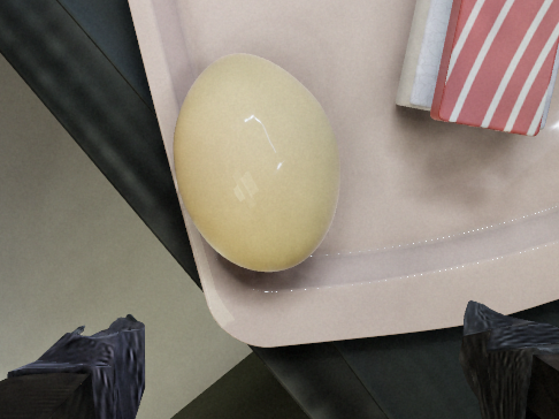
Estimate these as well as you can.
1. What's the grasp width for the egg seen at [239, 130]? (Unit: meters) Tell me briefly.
Somewhere near 0.042 metres.
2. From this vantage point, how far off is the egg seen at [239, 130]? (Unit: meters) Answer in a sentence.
The camera is 0.179 metres from the egg seen at [239, 130].
